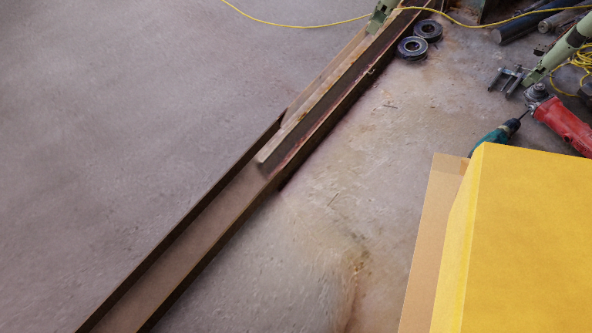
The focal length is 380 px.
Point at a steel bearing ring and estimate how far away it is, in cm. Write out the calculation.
Pixel: (405, 43)
Endpoints: (397, 48), (427, 48)
Span in pixels = 427 - 397 = 30 px
True span ≈ 9.7 cm
Depth = focal length × true span / span in pixels = 380 × 9.7 / 30 = 122.9 cm
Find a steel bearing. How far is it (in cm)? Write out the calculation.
Pixel: (418, 28)
Endpoints: (416, 23), (441, 37)
Span in pixels = √((441 - 416)² + (37 - 23)²) = 29 px
True span ≈ 10.2 cm
Depth = focal length × true span / span in pixels = 380 × 10.2 / 29 = 133.7 cm
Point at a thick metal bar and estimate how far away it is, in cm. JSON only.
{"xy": [496, 33], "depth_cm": 124.6}
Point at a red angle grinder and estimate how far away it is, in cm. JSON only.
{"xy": [565, 123], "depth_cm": 100.3}
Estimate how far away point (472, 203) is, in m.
0.441
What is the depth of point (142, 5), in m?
1.765
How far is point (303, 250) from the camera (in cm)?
99.1
